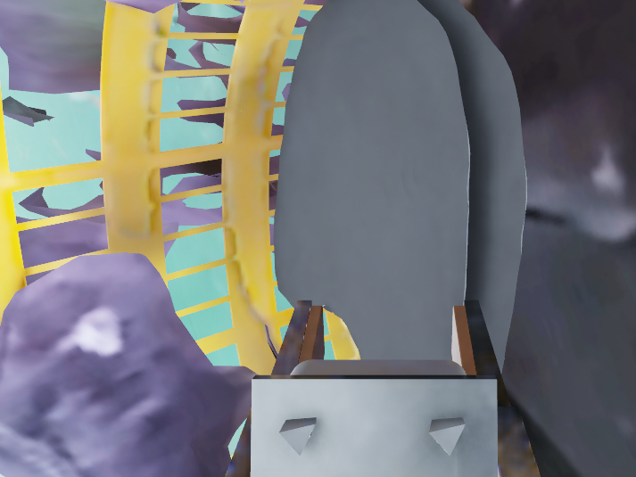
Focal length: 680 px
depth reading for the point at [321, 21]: 0.25 m.
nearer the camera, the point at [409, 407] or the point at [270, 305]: The point at [409, 407].
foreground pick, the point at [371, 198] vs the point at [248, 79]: The point at [371, 198].
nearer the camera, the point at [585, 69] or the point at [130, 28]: The point at [585, 69].
